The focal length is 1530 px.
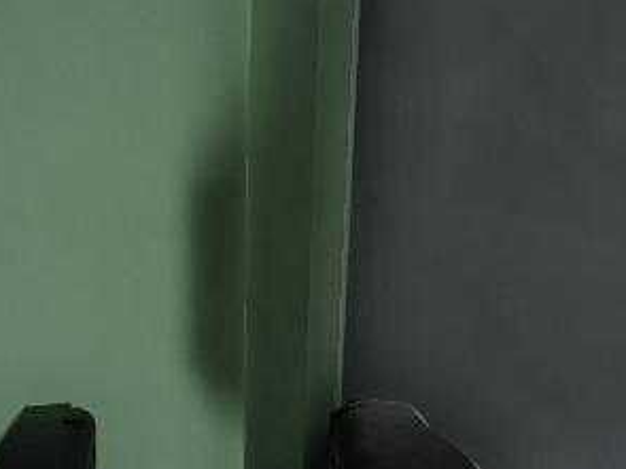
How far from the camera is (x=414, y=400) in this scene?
12.5cm

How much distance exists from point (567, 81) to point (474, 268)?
17 millimetres

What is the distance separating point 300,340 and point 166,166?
0.024 m

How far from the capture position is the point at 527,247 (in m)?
0.115

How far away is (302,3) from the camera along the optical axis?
0.097 meters

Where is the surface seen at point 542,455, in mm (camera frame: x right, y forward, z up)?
(18, 121, -17)

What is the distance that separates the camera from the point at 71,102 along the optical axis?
0.416 feet

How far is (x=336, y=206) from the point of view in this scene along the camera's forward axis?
4.16 inches

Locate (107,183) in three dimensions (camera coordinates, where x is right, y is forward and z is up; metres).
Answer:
(-0.017, 0.128, 0.004)

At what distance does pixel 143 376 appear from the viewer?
135mm

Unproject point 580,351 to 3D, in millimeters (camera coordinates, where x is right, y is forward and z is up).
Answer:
(20, 116, -9)

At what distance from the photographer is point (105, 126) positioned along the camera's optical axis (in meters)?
0.126

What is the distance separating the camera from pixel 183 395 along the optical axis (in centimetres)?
13.4

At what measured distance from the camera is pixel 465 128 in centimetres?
11.4
